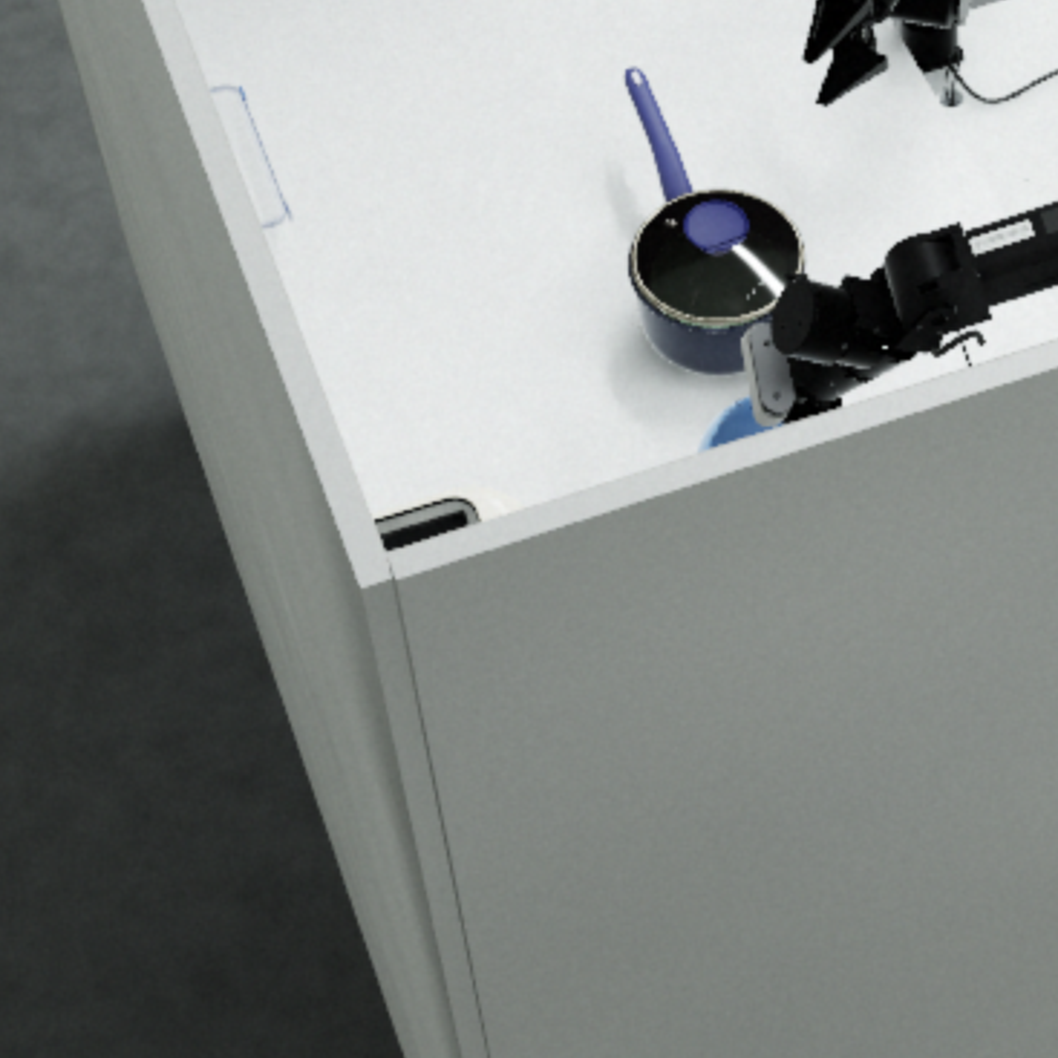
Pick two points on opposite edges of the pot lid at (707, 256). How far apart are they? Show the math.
Real size: about 15.7 cm
Endpoints: (631, 256), (803, 256)
Size in pixels = 803 - 631 = 172 px
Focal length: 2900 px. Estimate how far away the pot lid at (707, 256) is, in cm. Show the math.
Distance = focal length * real size / size in pixels = 2900 * 15.7 / 172 = 264.7 cm
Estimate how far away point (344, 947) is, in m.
3.135
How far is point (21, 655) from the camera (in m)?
3.356
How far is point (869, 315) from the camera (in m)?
2.297
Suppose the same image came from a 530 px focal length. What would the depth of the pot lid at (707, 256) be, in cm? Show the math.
Distance = focal length * real size / size in pixels = 530 * 15.7 / 172 = 48.4 cm
